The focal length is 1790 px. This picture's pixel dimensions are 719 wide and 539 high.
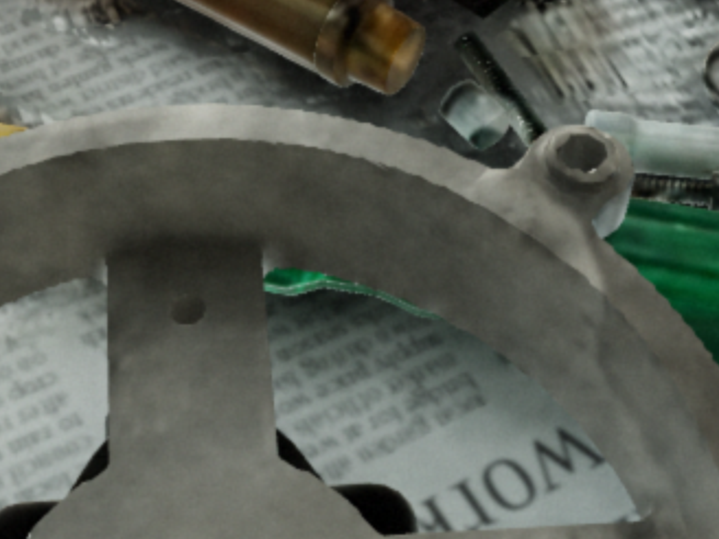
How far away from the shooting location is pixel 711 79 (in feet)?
0.757

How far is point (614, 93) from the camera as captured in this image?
0.231 metres

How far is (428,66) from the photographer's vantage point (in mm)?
232

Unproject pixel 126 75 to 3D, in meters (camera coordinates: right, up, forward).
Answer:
(-0.030, 0.025, 0.229)

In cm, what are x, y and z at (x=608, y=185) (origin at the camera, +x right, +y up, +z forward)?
(1.9, 0.7, 14.0)

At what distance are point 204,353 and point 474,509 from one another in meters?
0.059

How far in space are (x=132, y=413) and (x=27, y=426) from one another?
6.1 cm

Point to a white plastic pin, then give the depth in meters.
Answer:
[660, 156], 0.217 meters

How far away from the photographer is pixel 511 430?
20.0 cm

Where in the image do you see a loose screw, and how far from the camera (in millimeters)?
(527, 121), 221 millimeters

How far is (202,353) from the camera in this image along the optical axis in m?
0.144

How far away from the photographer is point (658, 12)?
0.240 metres

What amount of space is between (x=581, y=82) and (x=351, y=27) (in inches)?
1.29

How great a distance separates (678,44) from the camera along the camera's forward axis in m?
0.237

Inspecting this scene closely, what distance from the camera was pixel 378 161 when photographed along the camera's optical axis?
0.462ft

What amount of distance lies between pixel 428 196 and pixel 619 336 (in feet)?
0.061
